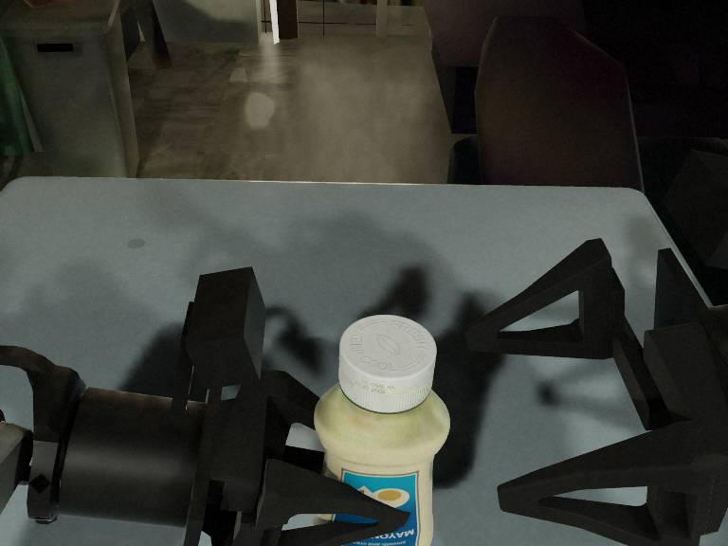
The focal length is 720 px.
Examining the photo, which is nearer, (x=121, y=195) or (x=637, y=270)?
(x=637, y=270)

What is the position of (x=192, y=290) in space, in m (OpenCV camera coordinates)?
(-0.169, 0.017, 0.718)

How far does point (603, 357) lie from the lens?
1.247 feet

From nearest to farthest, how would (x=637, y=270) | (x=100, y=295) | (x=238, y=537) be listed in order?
(x=238, y=537) < (x=100, y=295) < (x=637, y=270)

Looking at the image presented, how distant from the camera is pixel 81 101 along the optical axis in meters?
2.011

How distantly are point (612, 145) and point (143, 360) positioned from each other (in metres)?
1.362

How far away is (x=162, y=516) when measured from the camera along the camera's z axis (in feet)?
1.033

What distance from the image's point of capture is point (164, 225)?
81.2 centimetres

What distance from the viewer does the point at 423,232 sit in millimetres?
811

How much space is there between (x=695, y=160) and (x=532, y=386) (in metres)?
0.378

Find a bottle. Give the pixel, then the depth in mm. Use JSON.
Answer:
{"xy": [414, 438], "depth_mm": 308}

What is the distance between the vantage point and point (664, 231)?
824 mm

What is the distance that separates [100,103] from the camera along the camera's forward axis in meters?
2.022

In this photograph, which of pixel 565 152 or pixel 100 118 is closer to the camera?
pixel 565 152

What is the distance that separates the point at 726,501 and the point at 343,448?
0.149 m

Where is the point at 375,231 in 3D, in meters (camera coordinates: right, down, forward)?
(0.013, -0.046, 0.810)

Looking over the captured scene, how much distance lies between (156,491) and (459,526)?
0.878ft

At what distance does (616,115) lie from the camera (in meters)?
1.672
